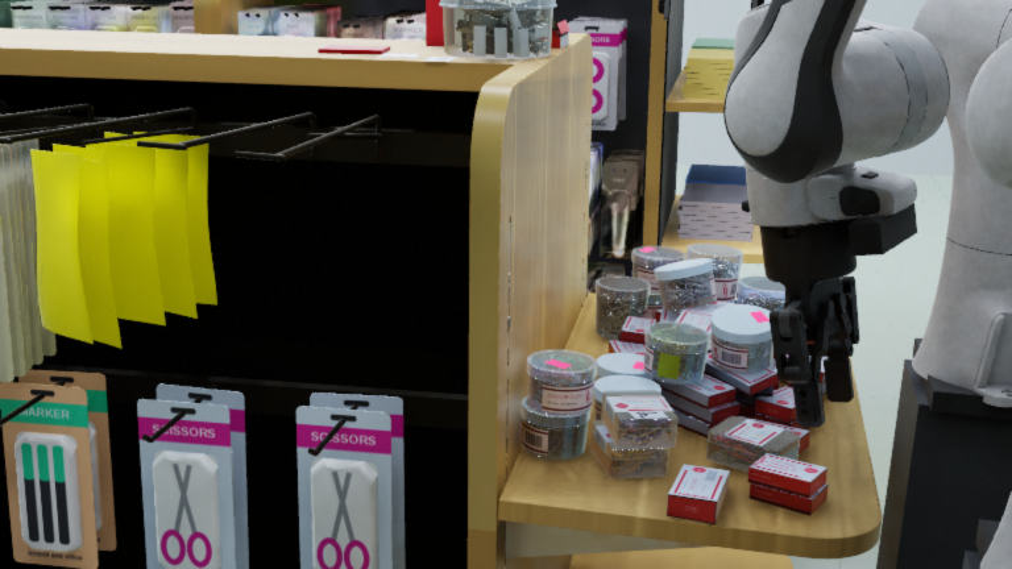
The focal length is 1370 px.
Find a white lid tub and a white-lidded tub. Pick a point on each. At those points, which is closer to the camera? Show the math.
White lid tub: at (695, 287), depth: about 139.0 cm
White-lidded tub: at (741, 356), depth: about 124.9 cm
Depths: 124.9 < 139.0
Answer: white-lidded tub
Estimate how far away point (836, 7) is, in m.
0.919
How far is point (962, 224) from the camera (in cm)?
133.7
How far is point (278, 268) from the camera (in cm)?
138.5
